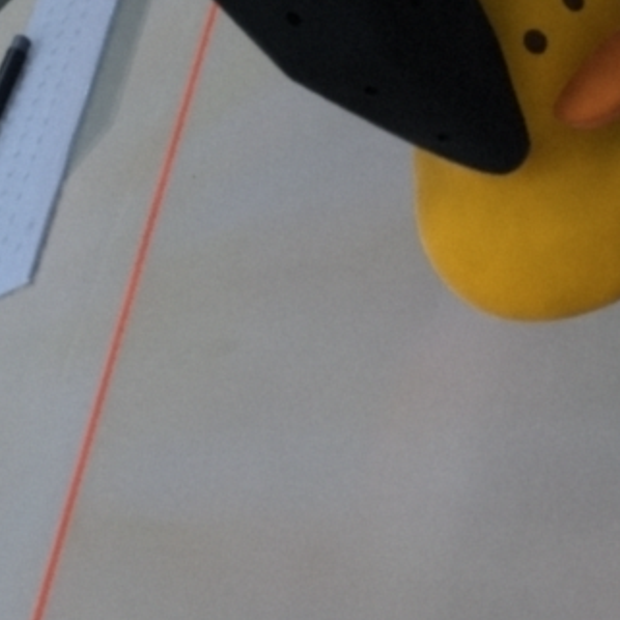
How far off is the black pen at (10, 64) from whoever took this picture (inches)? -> 26.2 inches
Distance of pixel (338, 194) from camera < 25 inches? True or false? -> True
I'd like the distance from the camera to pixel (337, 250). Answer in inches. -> 11.3 inches
